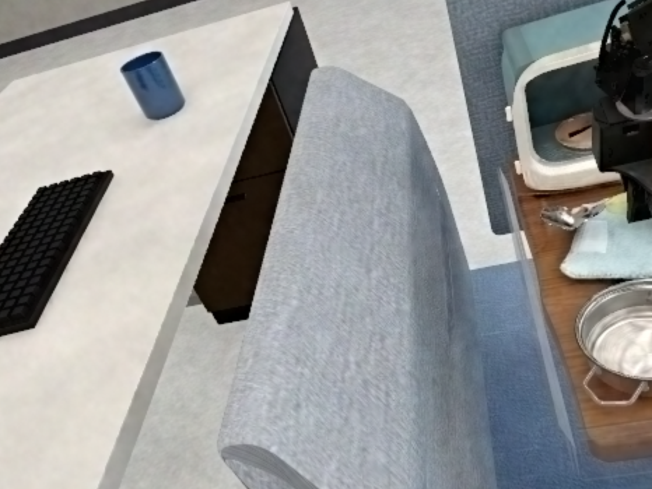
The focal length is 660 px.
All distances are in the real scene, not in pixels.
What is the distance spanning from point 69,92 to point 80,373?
1.01 m

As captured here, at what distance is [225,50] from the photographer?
4.746 ft

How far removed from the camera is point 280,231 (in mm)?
555

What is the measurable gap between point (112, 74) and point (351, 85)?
0.94 meters

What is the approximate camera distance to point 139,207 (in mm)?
982

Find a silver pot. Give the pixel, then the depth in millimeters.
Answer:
(649,355), 469 millimeters

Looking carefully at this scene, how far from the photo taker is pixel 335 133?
0.69 metres

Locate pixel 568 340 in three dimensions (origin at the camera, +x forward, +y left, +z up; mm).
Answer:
(508, -194, -77)

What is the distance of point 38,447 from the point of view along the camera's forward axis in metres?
0.64

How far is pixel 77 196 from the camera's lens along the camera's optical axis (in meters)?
1.03

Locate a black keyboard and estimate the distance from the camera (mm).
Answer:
(31, 254), 926 mm

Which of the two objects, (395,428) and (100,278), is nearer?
(395,428)

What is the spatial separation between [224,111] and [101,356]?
577 mm

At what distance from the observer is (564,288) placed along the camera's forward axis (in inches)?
21.86

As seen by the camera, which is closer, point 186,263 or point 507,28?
point 507,28

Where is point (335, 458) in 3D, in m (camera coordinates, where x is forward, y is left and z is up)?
(0.383, -0.006, -0.128)

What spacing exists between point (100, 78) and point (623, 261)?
1.33 m

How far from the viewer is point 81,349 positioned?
744 mm

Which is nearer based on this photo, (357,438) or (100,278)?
(357,438)
